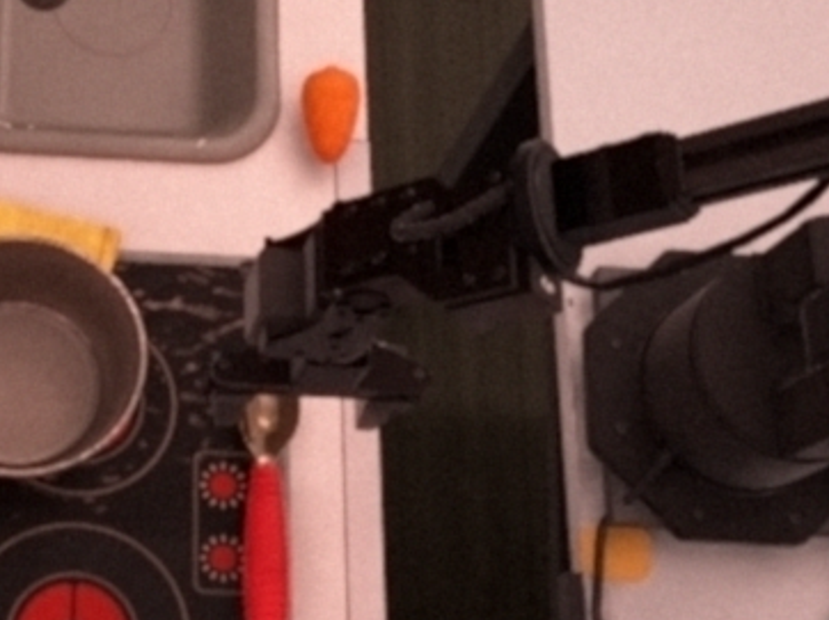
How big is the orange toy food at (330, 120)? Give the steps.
Physical size ≈ 5.2 cm
Edge pixels: (330, 64), (330, 164)
Apparent size = 164 - 64 = 100 px
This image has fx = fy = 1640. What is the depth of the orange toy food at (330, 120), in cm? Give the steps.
Distance from the camera = focal length × physical size / apparent size = 1640 × 5.2 / 100 = 85.3 cm
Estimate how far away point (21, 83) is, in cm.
91.8
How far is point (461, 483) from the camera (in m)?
1.374
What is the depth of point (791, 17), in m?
0.930
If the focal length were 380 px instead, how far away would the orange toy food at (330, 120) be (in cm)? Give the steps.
Distance from the camera = focal length × physical size / apparent size = 380 × 5.2 / 100 = 19.8 cm
